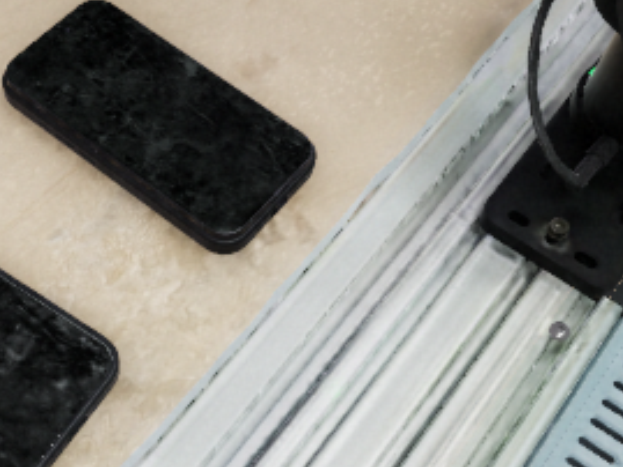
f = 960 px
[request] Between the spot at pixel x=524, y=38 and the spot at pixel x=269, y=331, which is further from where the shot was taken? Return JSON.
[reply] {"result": "spot at pixel x=524, y=38"}
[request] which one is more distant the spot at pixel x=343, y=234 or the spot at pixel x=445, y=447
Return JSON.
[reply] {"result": "spot at pixel x=343, y=234"}
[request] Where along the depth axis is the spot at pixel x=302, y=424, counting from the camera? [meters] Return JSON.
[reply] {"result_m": 0.407}
